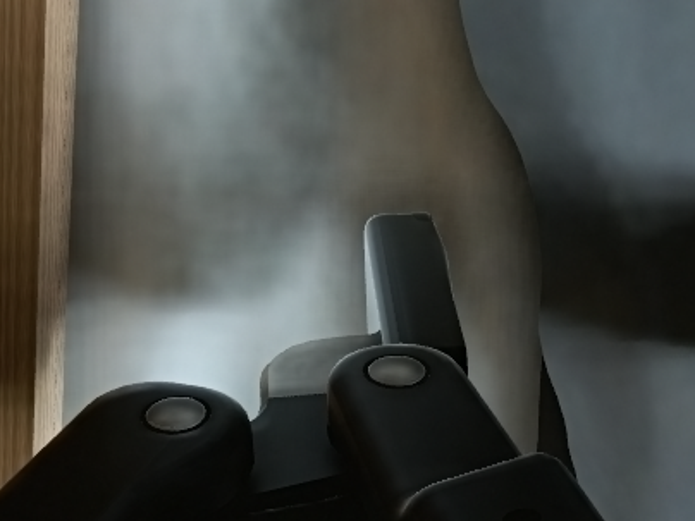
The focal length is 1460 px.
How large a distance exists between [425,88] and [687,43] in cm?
3.2

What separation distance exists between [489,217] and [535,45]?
0.03 metres

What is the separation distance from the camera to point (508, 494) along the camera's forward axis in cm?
9.7

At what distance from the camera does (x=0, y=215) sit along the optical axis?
0.473 ft

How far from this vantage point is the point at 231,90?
0.17m

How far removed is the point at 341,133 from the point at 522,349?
0.116ft

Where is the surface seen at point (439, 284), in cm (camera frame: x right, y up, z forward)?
(0.9, -0.2, 14.5)

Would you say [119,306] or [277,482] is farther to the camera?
[119,306]

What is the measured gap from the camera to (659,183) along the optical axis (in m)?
0.16

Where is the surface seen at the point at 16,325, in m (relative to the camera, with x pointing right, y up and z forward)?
(-0.034, -0.007, 0.150)

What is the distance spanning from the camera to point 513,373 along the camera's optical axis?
18.4cm

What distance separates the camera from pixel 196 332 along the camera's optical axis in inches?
7.15

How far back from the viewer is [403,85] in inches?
6.81

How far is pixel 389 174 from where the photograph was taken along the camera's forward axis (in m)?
0.18

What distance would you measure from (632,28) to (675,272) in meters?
0.03

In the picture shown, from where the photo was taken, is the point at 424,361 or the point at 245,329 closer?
the point at 424,361
